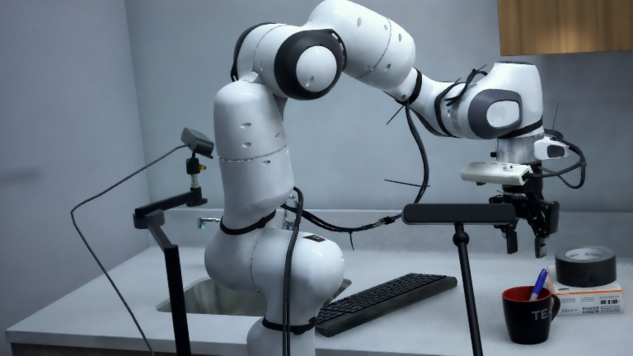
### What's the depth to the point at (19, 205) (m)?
Along the camera's viewing axis, the point at (19, 205) is 2.86 m out.

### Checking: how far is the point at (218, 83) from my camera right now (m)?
The depth of the point at (218, 83) is 2.83 m.

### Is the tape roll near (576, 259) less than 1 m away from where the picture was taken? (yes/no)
no

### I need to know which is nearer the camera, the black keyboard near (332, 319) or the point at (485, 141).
Comparing how far the black keyboard near (332, 319) and the point at (485, 141) are from the camera, the nearer is the black keyboard near (332, 319).

